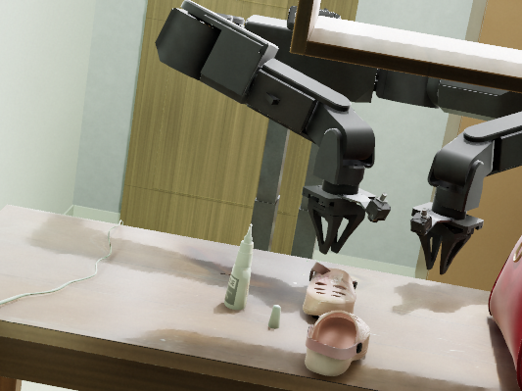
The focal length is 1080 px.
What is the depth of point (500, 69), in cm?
129.9
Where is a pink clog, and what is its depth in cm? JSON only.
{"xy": [345, 331], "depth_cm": 154.9}
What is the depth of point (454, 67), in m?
1.262
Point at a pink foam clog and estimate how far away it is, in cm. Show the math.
Location: (333, 286)
Edge pixels: (307, 288), (355, 298)
Size in the image = sqrt((355 - 307)^2 + (298 - 288)^2) = 49 px
Physical size ≈ 7.3 cm
Distance from the camera = focal length * physical size / size in the image = 1080 * 7.3 / 49 = 160.9 cm
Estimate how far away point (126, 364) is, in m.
1.465
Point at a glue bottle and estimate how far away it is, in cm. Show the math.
Location: (242, 261)
Edge pixels: (233, 309), (251, 236)
Size in the image = sqrt((251 - 233)^2 + (309 - 236)^2) = 75 px
Physical size ≈ 11.2 cm
Distance from the camera = focal length * physical size / size in the image = 1080 * 11.2 / 75 = 161.3 cm
